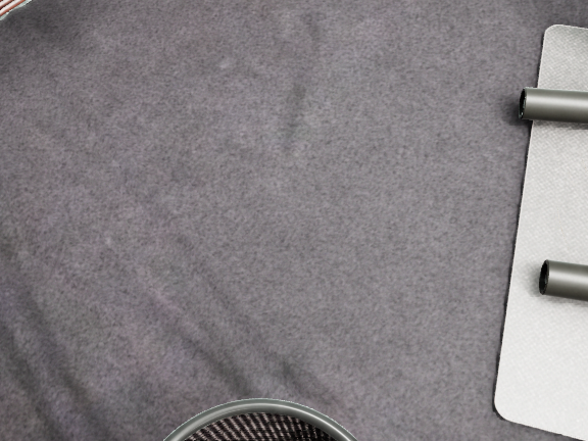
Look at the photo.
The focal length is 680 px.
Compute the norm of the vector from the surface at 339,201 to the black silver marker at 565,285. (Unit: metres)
0.119 metres
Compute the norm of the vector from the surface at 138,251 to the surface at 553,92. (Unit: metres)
0.236 metres
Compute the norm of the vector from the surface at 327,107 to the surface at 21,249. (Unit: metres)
0.190 metres
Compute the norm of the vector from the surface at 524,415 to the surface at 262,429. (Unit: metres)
0.127 metres
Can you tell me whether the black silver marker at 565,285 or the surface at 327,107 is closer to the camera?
the black silver marker at 565,285
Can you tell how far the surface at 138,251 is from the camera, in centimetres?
36.5 centimetres
